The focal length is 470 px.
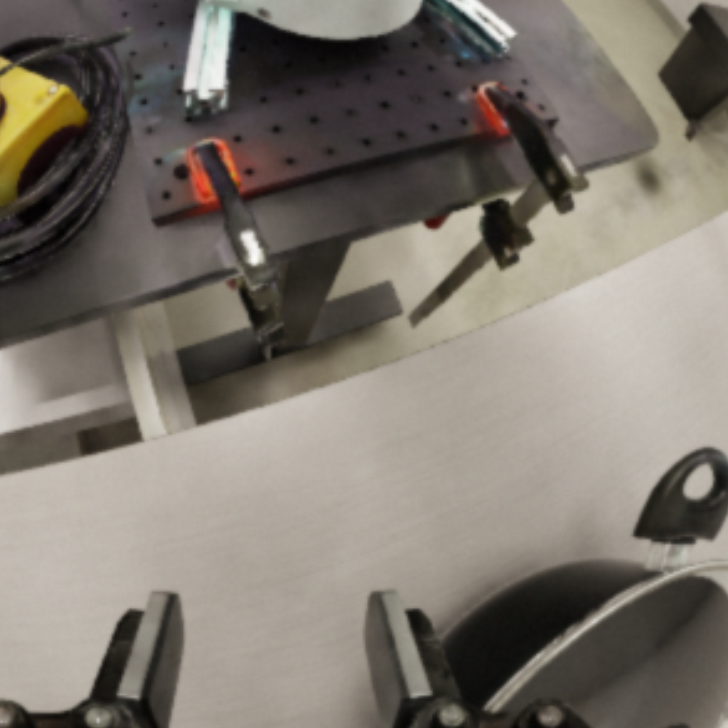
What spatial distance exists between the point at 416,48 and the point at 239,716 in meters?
0.486

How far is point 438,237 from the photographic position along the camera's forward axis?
135.4cm

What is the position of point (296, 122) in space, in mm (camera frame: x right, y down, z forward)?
(-38, -148, 264)

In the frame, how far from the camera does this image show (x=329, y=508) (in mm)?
288

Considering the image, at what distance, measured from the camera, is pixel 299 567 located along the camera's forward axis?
0.914ft

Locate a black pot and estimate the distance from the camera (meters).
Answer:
(498, 644), 0.223 meters

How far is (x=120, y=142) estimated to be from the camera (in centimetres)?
24.3

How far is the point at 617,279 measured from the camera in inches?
14.24

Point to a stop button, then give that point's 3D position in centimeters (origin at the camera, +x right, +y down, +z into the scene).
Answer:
(31,108), at (-17.4, -13.2, 17.9)

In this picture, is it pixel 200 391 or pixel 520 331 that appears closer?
pixel 520 331

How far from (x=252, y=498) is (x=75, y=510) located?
0.113 metres

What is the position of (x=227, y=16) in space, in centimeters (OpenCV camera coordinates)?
(-8.2, -22.7, 24.1)

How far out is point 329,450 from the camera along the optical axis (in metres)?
0.292

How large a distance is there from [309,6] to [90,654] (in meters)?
0.443

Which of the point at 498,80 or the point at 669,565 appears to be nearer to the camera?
the point at 669,565

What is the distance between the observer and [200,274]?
25.1cm

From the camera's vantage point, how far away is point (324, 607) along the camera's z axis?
278 mm

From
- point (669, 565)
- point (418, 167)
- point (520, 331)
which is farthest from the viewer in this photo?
point (520, 331)

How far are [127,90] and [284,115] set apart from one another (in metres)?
0.109
